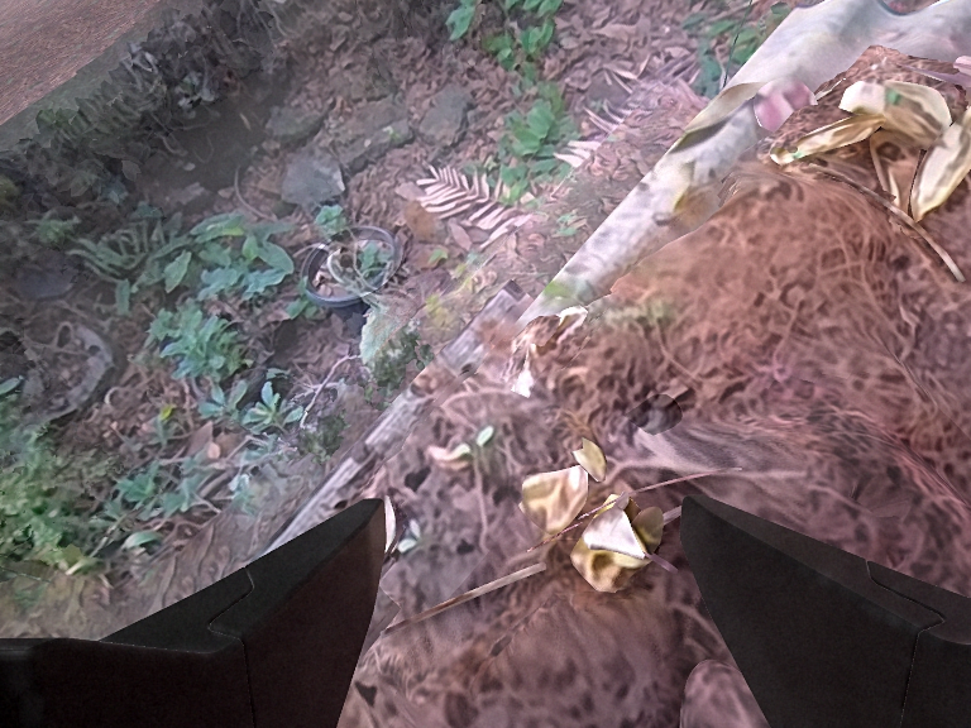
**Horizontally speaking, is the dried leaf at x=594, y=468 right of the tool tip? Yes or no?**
Yes.

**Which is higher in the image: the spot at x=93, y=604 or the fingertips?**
The fingertips.

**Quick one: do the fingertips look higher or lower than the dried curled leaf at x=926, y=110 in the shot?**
Lower.

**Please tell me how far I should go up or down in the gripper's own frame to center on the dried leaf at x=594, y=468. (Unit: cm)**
Down 4.9 centimeters.

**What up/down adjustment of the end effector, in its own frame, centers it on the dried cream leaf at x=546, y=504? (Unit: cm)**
Down 6.6 centimeters.

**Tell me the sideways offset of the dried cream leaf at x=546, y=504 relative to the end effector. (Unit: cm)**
Right 2.1 centimeters.

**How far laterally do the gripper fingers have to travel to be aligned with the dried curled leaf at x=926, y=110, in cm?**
Right 26.4 centimeters.

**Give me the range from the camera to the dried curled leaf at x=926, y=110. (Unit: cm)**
31.8 centimeters.

